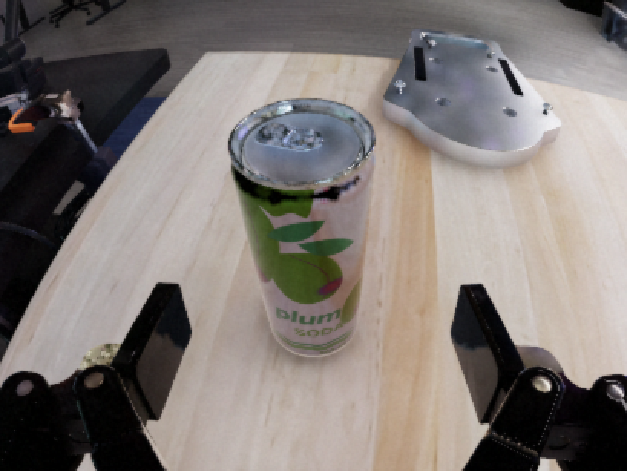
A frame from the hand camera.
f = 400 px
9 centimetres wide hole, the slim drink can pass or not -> Yep
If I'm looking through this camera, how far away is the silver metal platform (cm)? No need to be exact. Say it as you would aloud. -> Thirty-six centimetres
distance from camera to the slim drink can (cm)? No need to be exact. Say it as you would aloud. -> Thirteen centimetres
